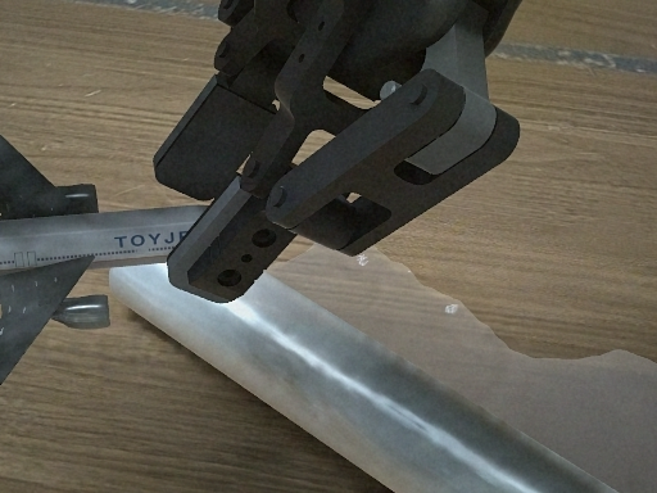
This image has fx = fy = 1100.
please estimate depth for the surface at (526, 217)
Use cm. A rough figure will do. Answer in a sentence.
The depth is 55 cm.
How far into the scene is the surface at (534, 71), counting from the camera? Use cm. A rough figure will do. Tell me briefly.
Roughly 65 cm from the viewpoint.
What distance separates the surface at (388, 68) from the camera? Use cm. A rough figure will do. Tell me briefly.
About 26 cm from the camera.
